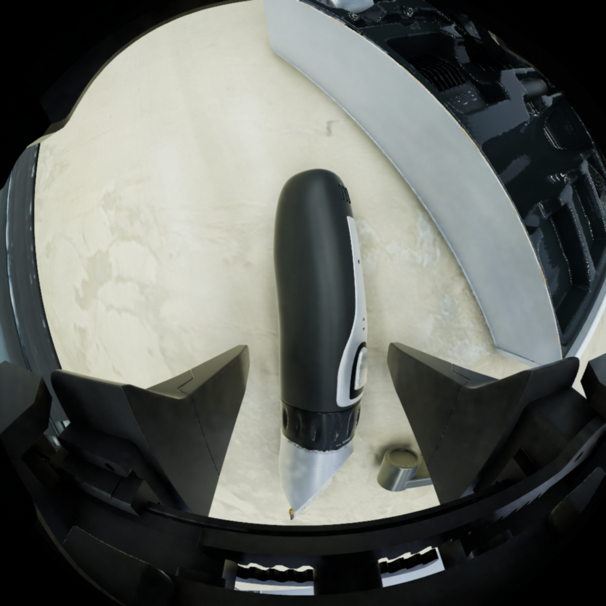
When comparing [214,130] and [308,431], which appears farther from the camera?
[214,130]

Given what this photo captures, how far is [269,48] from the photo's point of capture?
0.112 m

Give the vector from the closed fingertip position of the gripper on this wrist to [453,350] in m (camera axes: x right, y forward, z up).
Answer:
(0.086, 0.023, -0.006)

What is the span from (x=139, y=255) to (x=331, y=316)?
0.389 feet

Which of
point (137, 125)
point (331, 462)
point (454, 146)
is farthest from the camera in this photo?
point (137, 125)

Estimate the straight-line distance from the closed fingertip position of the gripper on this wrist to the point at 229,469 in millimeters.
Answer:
110

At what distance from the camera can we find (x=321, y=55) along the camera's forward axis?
0.087 metres

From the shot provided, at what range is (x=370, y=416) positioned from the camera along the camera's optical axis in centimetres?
13.5

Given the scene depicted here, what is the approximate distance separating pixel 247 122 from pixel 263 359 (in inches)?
5.52

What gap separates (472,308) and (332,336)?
0.342 ft

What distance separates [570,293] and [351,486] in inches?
7.76

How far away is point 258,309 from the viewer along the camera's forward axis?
128 mm

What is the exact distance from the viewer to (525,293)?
0.083 meters

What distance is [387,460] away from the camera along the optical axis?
0.396ft

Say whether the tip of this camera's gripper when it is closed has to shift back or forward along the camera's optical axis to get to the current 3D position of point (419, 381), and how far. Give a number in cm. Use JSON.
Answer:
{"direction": "back", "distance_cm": 3.1}

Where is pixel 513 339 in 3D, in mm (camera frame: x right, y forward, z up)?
(125, 108, -22)

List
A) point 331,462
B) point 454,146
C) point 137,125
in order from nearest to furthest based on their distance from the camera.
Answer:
point 454,146 < point 331,462 < point 137,125

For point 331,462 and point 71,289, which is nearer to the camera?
point 331,462

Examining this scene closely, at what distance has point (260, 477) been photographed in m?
0.138

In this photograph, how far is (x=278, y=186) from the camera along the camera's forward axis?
0.404ft

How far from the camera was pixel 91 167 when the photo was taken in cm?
11.8

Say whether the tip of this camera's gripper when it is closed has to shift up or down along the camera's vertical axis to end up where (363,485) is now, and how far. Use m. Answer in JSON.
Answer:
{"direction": "down", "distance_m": 0.107}

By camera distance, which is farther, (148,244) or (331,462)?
(148,244)

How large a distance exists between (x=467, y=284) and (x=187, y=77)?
0.242 meters

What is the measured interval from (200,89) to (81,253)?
0.141 metres

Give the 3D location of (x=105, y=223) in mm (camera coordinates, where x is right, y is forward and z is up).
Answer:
(-131, 122, 53)

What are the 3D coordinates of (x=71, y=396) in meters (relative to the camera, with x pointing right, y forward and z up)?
(-0.052, 0.035, -0.021)
